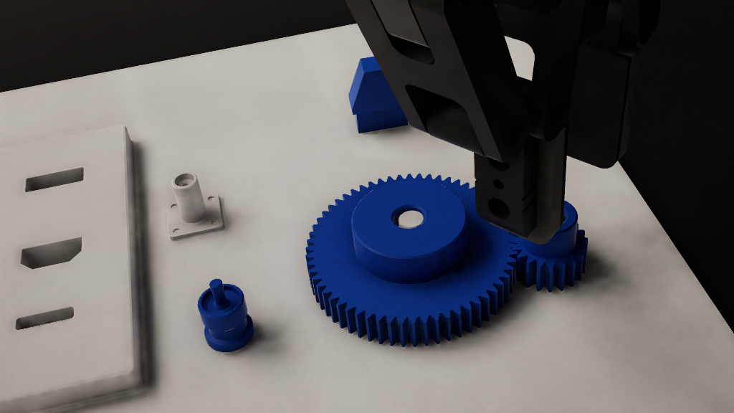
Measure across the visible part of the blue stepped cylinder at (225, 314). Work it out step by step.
True size ≈ 1.3 cm
Edges: (202, 320), (247, 309)
Size in pixels = √((247 - 202)² + (320 - 309)²) = 46 px
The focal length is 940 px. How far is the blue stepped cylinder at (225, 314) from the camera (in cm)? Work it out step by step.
Distance = focal length · true size / size in pixels = 940 · 1.3 / 46 = 26.6 cm
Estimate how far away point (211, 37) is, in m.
0.407
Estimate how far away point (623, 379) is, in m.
0.248
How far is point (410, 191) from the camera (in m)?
0.280
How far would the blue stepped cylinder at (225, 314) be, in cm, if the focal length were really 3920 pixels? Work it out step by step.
Distance = focal length · true size / size in pixels = 3920 · 1.3 / 46 = 110.8 cm
